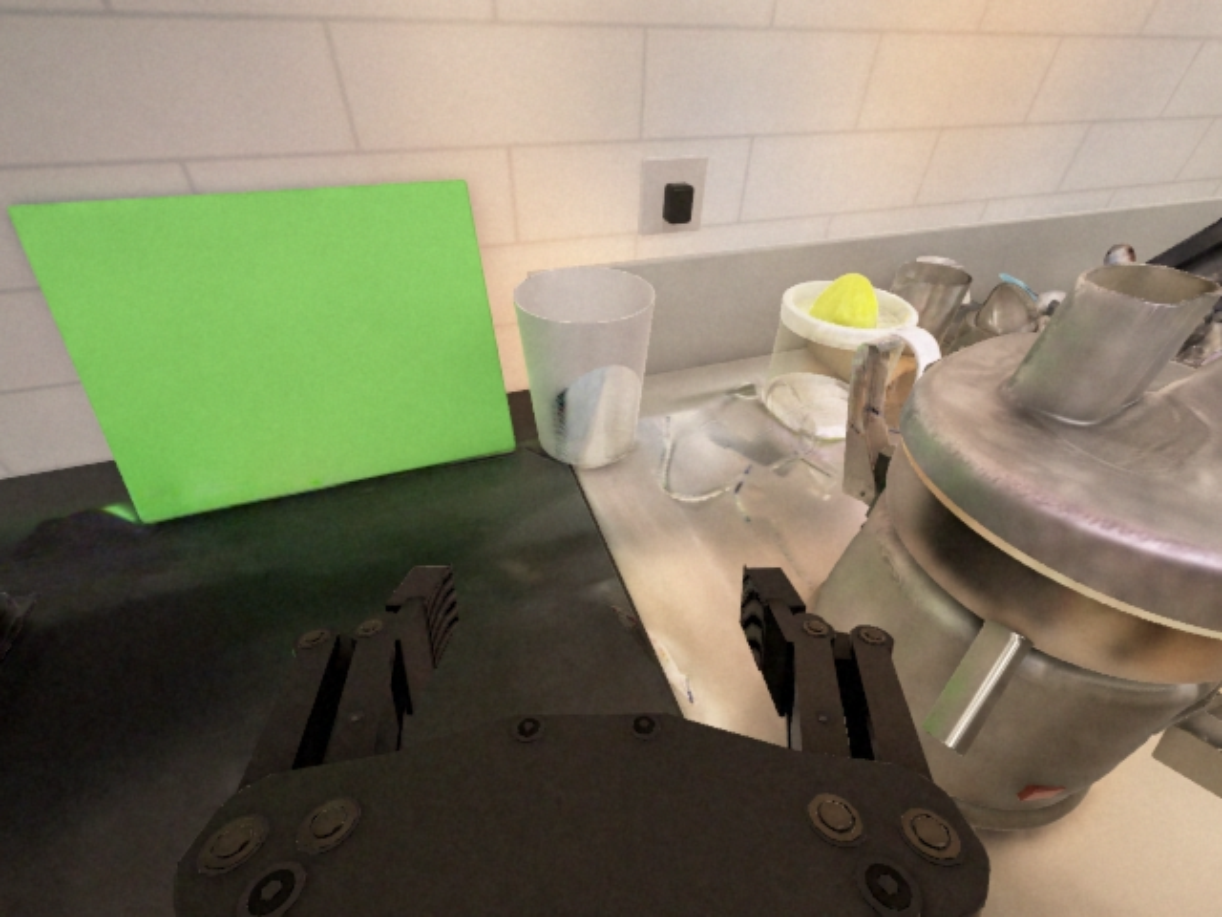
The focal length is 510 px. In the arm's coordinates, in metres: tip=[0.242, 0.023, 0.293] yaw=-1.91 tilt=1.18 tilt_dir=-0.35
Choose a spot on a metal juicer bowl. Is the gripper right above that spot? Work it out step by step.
Metal juicer bowl: at (969, 570)
Spot straight below the gripper: (599, 865)
Error right in the image ≈ 0.182 m
Error up in the image ≈ 0.077 m
Image right, in the arm's axes = (cos(yaw), sin(yaw)) = (cos(-1.91), sin(-1.91)) = (-0.333, -0.943)
Image up, in the arm's axes = (-sin(yaw), cos(yaw)) = (0.943, -0.333)
Move = error right × image right + error up × image up = 0.182 × (-0.333, -0.943) + 0.077 × (0.943, -0.333) = (0.012, -0.197) m
Goal = tip + move = (0.242, 0.023) + (0.012, -0.197) = (0.254, -0.174) m
Distance to move = √(0.012² + (-0.197)²) = 0.197 m
Lined up (within 0.02 m)? 0.197 ≥ 0.02, so no
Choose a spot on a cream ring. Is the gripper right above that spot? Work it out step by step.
Cream ring: at (1060, 579)
Spot straight below the gripper: (599, 865)
Error right in the image ≈ 0.194 m
Error up in the image ≈ 0.052 m
Image right, in the arm's axes = (cos(yaw), sin(yaw)) = (cos(-1.91), sin(-1.91)) = (-0.333, -0.943)
Image up, in the arm's axes = (-sin(yaw), cos(yaw)) = (0.943, -0.333)
Move = error right × image right + error up × image up = 0.194 × (-0.333, -0.943) + 0.052 × (0.943, -0.333) = (-0.016, -0.200) m
Goal = tip + move = (0.242, 0.023) + (-0.016, -0.200) = (0.226, -0.177) m
Distance to move = √((-0.016)² + (-0.200)²) = 0.201 m
Lined up (within 0.02 m)? 0.201 ≥ 0.02, so no
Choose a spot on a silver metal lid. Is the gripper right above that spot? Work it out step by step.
Silver metal lid: at (1125, 522)
Spot straight below the gripper: (599, 865)
Error right in the image ≈ 0.201 m
Error up in the image ≈ 0.054 m
Image right, in the arm's axes = (cos(yaw), sin(yaw)) = (cos(-1.91), sin(-1.91)) = (-0.333, -0.943)
Image up, in the arm's axes = (-sin(yaw), cos(yaw)) = (0.943, -0.333)
Move = error right × image right + error up × image up = 0.201 × (-0.333, -0.943) + 0.054 × (0.943, -0.333) = (-0.016, -0.208) m
Goal = tip + move = (0.242, 0.023) + (-0.016, -0.208) = (0.226, -0.185) m
Distance to move = √((-0.016)² + (-0.208)²) = 0.209 m
Lined up (within 0.02 m)? 0.209 ≥ 0.02, so no
